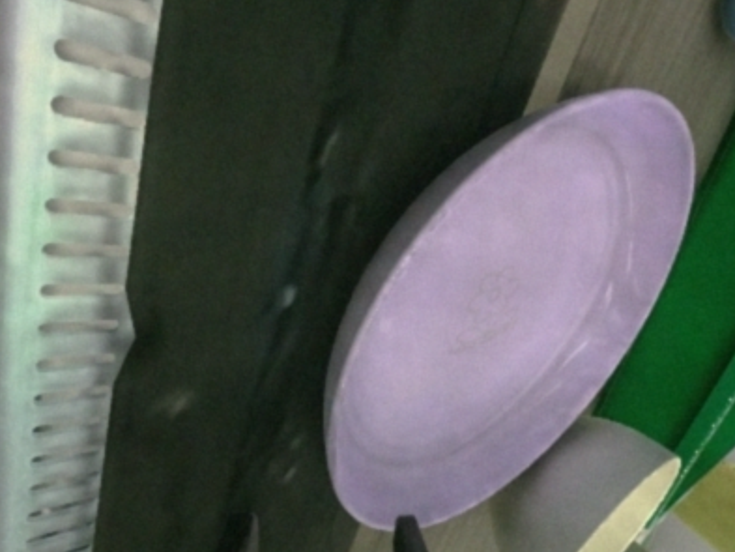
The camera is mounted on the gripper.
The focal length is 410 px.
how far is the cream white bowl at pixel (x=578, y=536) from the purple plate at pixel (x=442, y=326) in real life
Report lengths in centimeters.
12.8 cm.
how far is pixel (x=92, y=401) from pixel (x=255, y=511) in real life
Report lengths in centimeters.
9.2 cm.
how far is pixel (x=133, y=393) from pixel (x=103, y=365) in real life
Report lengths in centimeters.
1.2 cm.
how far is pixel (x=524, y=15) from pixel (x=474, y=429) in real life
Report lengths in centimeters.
20.2 cm.
